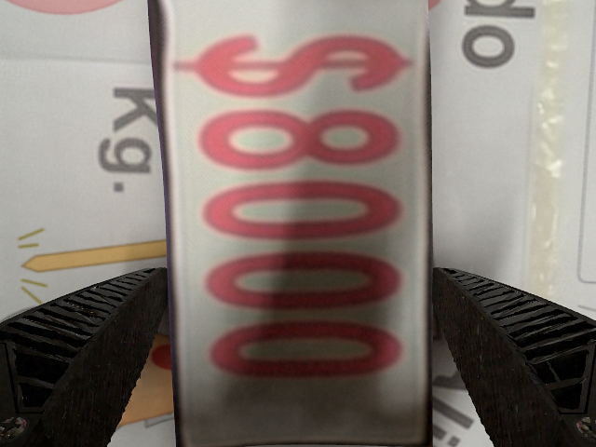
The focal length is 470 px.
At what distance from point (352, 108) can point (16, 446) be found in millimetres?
120

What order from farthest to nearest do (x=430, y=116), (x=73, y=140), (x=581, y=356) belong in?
1. (x=73, y=140)
2. (x=430, y=116)
3. (x=581, y=356)

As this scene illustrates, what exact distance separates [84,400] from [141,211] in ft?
0.311

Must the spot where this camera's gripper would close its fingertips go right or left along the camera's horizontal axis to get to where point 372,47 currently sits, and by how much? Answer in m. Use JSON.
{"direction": "right", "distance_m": 0.023}

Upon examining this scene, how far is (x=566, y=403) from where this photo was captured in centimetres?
9.2

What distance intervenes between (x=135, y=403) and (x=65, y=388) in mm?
109

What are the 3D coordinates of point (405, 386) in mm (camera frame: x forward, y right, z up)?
(153, 35, -53)

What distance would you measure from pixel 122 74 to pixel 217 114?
56 millimetres

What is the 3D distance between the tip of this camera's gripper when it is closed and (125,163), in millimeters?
77

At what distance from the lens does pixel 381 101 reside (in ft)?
0.484

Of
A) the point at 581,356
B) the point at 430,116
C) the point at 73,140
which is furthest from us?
the point at 73,140

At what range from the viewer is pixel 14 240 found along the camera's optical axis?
0.180m

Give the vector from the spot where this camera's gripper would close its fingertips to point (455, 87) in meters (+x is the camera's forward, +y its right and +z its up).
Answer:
(0.024, 0.063, 0.067)

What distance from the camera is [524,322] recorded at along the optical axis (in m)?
0.109

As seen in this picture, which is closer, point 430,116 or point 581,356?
point 581,356

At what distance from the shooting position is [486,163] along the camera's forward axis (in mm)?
190

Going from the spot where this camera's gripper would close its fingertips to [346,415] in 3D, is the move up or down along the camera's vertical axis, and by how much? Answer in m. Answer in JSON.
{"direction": "down", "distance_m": 0.051}

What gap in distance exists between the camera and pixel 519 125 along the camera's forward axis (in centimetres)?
19.0

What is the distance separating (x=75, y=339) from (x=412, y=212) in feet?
0.330

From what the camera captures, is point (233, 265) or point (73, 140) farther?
point (73, 140)

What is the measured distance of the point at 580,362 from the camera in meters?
0.101

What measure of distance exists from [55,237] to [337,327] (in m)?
0.114

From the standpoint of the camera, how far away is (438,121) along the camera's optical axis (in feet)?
0.616

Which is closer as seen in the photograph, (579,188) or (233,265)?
(233,265)

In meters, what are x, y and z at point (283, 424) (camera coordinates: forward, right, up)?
(0.155, -0.005, -0.067)

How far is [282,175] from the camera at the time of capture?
149 mm

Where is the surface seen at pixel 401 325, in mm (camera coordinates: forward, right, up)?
(152, 34, -33)
